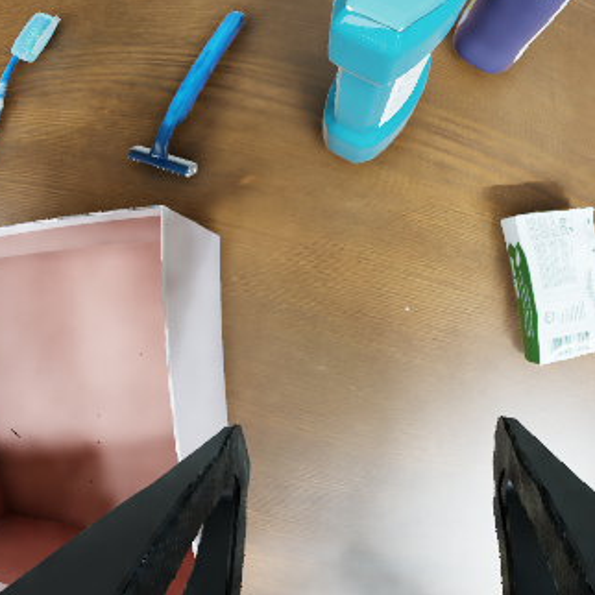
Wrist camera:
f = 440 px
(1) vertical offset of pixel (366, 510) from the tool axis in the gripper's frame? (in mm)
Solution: The TCP, moving up or down in gripper coordinates to center on pixel (366, 510), needs to go 144 mm down.
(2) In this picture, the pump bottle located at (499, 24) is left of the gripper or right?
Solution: I'd say right.
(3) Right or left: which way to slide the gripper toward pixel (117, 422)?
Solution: Going by the photo, left.
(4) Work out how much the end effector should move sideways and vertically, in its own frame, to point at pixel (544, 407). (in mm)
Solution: The alignment correction needed for pixel (544, 407) in the gripper frame is 113 mm to the right and 91 mm down.
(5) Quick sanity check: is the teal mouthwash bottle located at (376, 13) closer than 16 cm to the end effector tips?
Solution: yes
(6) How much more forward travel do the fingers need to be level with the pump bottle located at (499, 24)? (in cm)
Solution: Around 16.5 cm to go.
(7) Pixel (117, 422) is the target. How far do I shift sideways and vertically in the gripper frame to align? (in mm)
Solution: In the gripper's own frame, pointing the fingers straight at pixel (117, 422) calls for a shift of 152 mm to the left and 86 mm down.
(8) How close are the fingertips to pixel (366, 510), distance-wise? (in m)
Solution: About 0.171 m from pixel (366, 510).
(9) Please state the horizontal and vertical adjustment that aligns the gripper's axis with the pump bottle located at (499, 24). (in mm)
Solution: Move the gripper 69 mm to the right and 130 mm up.
